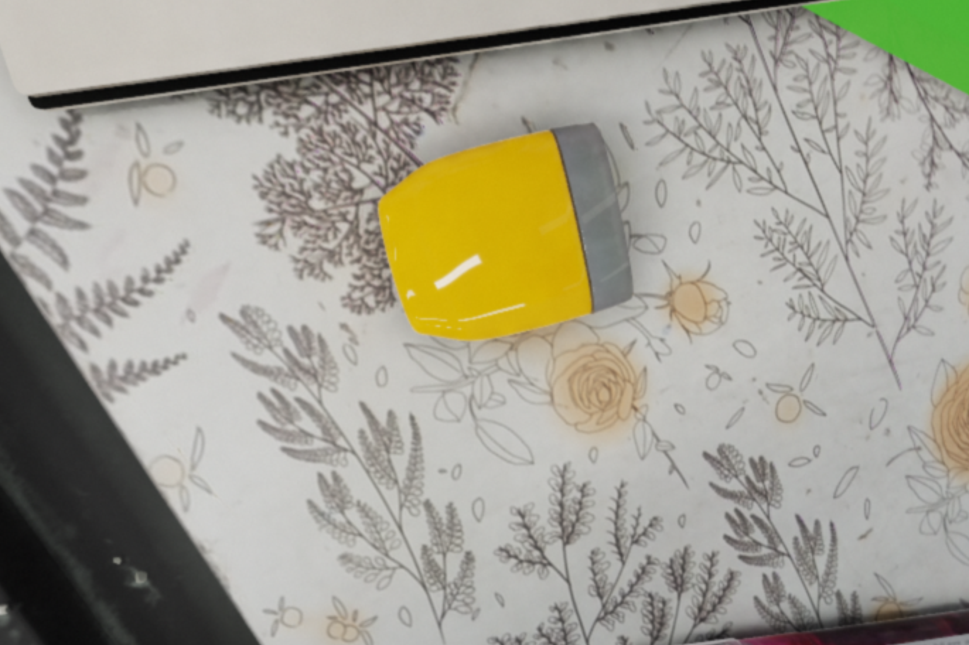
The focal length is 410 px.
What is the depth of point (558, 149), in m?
0.090
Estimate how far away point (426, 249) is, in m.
0.087
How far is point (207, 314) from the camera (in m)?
0.103
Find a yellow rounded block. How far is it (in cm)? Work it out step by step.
Position in the image: (481, 235)
Endpoints: (459, 151), (506, 336)
Apparent size = sqrt((506 - 459)^2 + (336 - 151)^2) = 191 px
Real size ≈ 4.2 cm
Depth = focal length * real size / apparent size = 410 * 4.2 / 191 = 9.0 cm
